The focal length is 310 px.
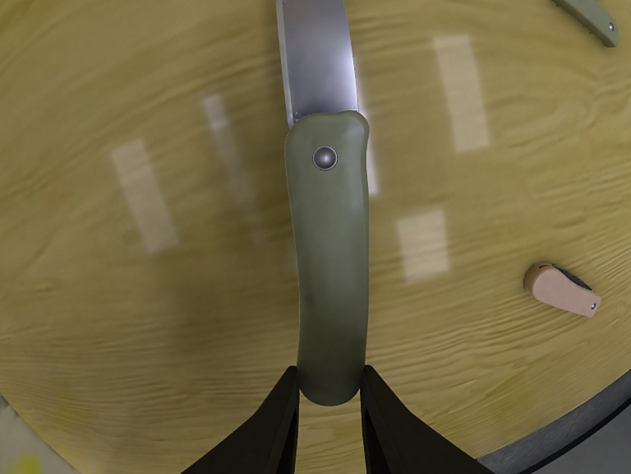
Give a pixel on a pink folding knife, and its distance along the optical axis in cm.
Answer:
[561,293], 15.7 cm

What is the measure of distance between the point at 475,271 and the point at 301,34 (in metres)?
0.150

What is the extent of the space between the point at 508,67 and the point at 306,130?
12.6cm

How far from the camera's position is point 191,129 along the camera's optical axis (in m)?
0.124

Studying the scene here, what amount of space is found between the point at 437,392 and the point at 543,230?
0.448ft

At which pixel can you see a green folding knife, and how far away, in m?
(591,25), 0.095 m

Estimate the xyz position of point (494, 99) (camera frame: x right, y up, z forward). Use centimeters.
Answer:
(8.8, 6.8, 12.3)

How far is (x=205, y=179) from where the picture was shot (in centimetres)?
13.3

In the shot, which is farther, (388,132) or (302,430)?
(302,430)

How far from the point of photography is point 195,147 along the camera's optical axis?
0.128 m

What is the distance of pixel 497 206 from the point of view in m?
0.144

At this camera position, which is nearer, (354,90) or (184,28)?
(354,90)

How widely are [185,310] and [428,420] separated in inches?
8.12

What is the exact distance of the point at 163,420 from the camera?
20.1 centimetres

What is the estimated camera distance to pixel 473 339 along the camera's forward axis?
0.583 feet

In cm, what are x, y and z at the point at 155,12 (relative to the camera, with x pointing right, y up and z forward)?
(-7.4, 10.3, 10.2)

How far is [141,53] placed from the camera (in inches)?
4.28

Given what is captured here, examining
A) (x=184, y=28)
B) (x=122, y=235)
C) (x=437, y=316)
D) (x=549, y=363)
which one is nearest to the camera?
(x=184, y=28)

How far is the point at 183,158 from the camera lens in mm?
129
